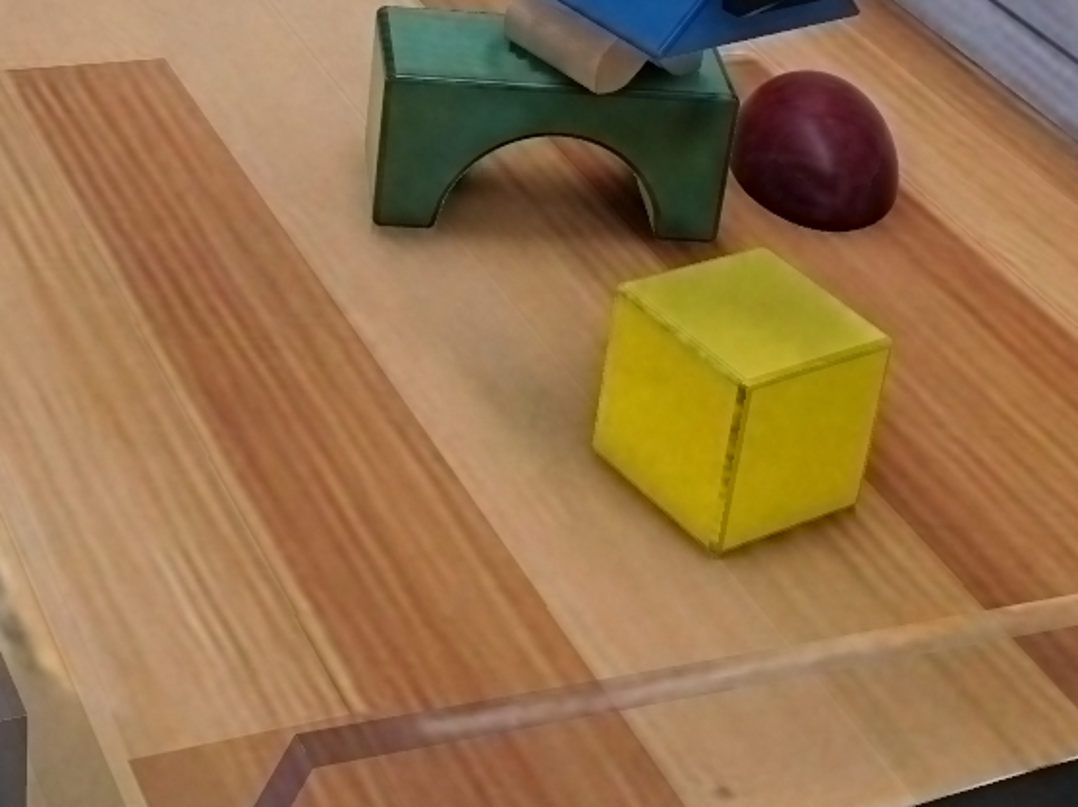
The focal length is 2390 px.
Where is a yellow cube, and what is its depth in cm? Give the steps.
Pixel: (779, 421)
Opposite edges: (603, 373), (875, 427)
Size in pixels = sqrt((875 - 603)^2 + (427 - 373)^2) = 277 px
Actual size: about 4.0 cm
Depth = focal length * actual size / size in pixels = 2390 * 4.0 / 277 = 34.5 cm
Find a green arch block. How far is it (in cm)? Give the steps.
Pixel: (420, 118)
Opposite edges: (367, 115), (734, 139)
Size in pixels = sqrt((734 - 367)^2 + (139 - 115)^2) = 368 px
Actual size: about 6.2 cm
Depth = focal length * actual size / size in pixels = 2390 * 6.2 / 368 = 40.3 cm
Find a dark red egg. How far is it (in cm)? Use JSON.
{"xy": [829, 126], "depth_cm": 43.4}
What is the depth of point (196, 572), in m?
0.318
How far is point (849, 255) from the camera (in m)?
0.421
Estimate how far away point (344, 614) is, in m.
0.314
